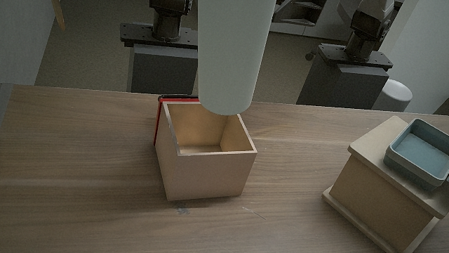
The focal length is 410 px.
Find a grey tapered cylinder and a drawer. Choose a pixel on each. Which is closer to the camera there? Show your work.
Grey tapered cylinder: pixel (233, 43), depth ≈ 44.5 cm
Drawer: pixel (205, 143), depth ≈ 67.4 cm
Compare the depths: 44.5 < 67.4
Answer: grey tapered cylinder
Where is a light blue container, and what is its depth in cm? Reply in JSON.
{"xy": [427, 152], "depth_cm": 60.8}
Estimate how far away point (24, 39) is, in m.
1.773
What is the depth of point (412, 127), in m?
0.633
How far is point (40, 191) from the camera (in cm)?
53.9
